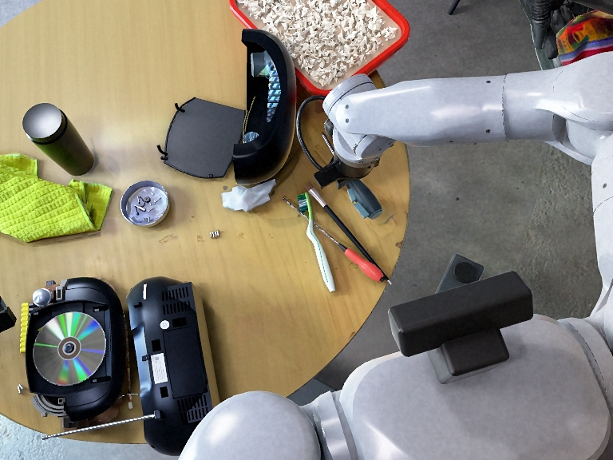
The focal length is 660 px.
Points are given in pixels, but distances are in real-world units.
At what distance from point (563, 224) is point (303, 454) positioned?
1.60 metres

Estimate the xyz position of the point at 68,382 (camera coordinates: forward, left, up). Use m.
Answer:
(1.053, 0.381, -0.243)

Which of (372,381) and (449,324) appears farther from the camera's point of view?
(372,381)

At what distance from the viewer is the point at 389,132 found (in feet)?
2.77

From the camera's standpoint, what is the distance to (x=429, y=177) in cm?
201.4

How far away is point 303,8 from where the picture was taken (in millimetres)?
1269

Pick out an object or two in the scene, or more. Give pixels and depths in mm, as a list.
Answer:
- red screwdriver (373, 272): 1135 mm
- dark grey lid (198, 135): 1254 mm
- silver cd (57, 335): 1079 mm
- yellow-green cloth (26, 213): 1198 mm
- white crumpled tissue (240, 193): 1203 mm

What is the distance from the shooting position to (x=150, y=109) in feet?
4.22

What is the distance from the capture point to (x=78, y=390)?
41.47 inches

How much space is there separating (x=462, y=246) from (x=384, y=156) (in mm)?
797

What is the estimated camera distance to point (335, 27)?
1258 mm

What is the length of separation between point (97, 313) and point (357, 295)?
1.437 feet

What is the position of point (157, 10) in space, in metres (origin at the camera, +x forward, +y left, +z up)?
(1.360, 0.307, 0.452)

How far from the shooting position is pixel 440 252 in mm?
1935

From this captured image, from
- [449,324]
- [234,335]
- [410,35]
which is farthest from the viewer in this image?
[410,35]

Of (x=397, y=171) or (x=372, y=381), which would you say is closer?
(x=372, y=381)

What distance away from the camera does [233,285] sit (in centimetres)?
116.3

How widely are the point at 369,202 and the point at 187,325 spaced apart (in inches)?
14.31
